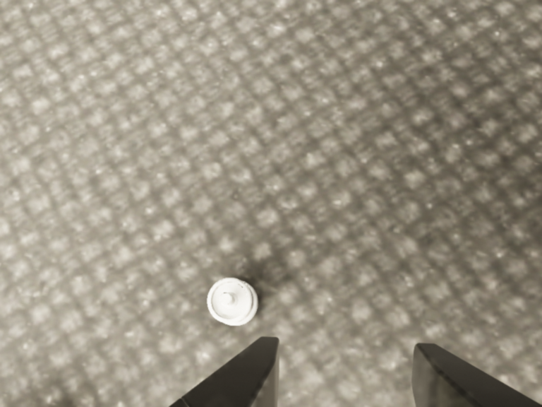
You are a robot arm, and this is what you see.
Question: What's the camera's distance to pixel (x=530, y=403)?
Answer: 72 mm

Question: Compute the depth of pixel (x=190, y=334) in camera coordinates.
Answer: 158 mm

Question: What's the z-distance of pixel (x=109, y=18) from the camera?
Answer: 191 mm

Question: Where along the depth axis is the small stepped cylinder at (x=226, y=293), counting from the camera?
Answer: 138 mm

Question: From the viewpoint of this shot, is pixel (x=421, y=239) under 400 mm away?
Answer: Yes

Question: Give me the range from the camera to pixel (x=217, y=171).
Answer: 172 mm

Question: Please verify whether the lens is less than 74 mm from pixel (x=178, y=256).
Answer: No

